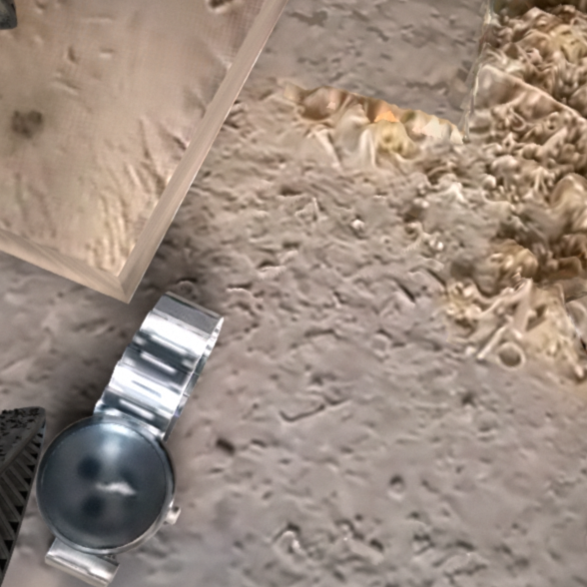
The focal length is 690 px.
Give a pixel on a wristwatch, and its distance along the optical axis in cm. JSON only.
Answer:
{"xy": [102, 484], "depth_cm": 21.5}

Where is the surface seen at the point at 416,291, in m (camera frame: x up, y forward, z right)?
(0.001, 0.264, 0.047)

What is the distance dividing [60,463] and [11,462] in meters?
0.07

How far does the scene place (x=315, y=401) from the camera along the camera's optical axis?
24.7cm

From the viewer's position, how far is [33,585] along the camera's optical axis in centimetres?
21.9

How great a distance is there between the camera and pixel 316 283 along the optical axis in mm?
260

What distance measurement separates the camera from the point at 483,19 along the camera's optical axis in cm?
30.3

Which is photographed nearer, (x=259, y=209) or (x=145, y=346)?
(x=145, y=346)

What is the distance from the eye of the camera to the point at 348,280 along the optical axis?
0.26 meters

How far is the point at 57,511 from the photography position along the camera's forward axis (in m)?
0.21

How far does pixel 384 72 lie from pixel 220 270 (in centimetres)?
11.1

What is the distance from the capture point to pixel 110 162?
22.7cm

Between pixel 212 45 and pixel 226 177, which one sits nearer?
pixel 212 45

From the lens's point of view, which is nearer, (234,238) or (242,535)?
(242,535)

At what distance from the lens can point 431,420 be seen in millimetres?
250

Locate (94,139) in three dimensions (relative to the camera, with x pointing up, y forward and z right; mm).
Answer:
(51, 229, -66)

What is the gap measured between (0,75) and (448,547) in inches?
8.74

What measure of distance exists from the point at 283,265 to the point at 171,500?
9.4 centimetres
